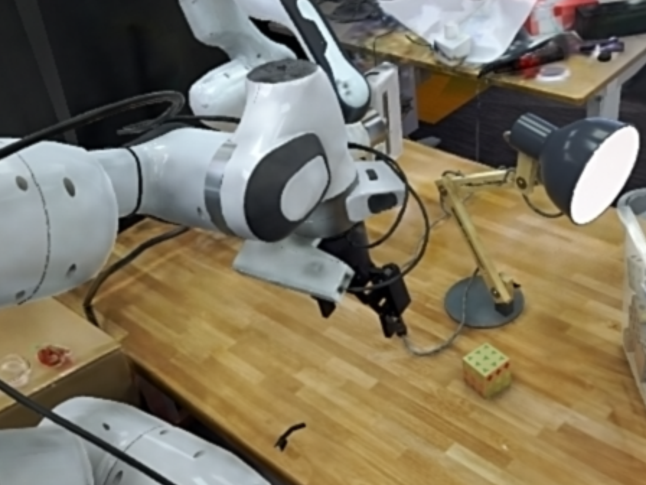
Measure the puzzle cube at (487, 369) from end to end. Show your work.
Physical span: about 8.1 cm
Endpoints: (467, 383), (507, 357)
Span in pixels = sqrt((507 - 467)^2 + (383 - 357)^2) = 48 px
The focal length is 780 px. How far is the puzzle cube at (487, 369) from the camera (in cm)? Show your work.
Distance = focal length * physical span / span in pixels = 780 * 8.1 / 48 = 131.6 cm
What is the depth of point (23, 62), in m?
2.223
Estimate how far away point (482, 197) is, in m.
1.755
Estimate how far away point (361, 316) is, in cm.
147.3
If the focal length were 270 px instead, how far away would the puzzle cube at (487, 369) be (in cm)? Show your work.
Distance = focal length * physical span / span in pixels = 270 * 8.1 / 48 = 45.6 cm
